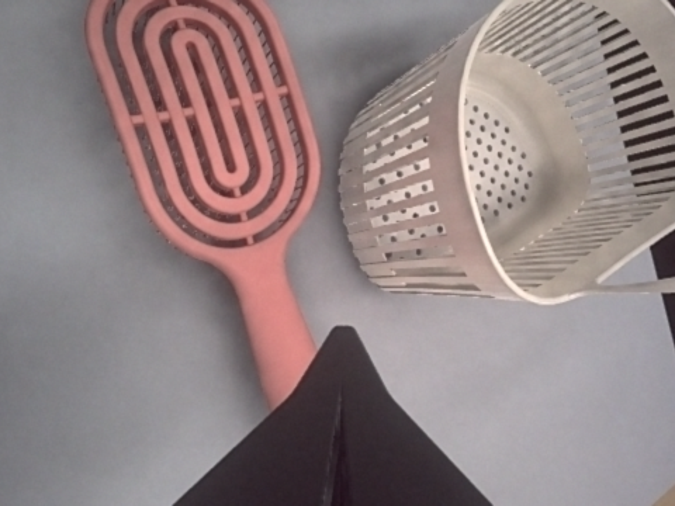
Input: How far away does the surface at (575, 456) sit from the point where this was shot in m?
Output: ~0.330 m
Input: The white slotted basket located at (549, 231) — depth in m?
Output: ~0.286 m
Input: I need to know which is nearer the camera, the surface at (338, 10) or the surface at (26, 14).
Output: the surface at (26, 14)
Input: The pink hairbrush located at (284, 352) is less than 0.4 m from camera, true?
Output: yes
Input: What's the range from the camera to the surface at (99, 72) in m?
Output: ~0.185 m
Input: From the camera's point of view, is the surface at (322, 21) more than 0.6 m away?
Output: no
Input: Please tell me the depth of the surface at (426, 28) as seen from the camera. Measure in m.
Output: ~0.300 m
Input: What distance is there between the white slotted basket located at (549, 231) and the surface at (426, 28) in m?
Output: ~0.131 m
